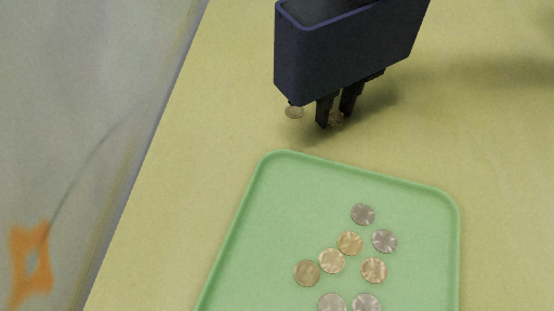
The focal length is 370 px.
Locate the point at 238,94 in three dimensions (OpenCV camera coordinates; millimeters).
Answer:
(-48, -76, 462)

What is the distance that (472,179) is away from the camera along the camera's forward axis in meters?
0.391

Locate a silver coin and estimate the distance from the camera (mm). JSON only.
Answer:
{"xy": [361, 217], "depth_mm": 357}

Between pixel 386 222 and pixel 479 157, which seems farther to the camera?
pixel 479 157

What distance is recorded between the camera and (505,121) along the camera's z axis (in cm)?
44.2

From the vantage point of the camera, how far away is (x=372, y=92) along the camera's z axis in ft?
1.538

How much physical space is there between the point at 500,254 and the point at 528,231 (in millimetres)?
42

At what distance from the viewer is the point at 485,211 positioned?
1.210 ft

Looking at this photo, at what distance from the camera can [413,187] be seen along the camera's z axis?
14.82 inches

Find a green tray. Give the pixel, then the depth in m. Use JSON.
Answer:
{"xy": [295, 194], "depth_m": 0.374}

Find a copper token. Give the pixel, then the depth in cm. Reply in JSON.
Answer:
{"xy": [377, 270], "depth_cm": 32.6}

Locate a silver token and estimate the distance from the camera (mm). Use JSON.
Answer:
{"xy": [385, 238], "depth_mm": 345}

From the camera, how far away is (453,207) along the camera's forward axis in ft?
1.184

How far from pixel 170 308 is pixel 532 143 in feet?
1.387

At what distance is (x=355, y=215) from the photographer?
35.8cm

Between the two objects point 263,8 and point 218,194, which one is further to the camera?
point 263,8

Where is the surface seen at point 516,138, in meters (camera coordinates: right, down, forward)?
(0.276, -0.019, 0.426)

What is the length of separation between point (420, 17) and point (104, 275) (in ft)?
1.219

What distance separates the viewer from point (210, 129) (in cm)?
42.8

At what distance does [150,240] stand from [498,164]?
37.0 centimetres

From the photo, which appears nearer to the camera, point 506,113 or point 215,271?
point 215,271
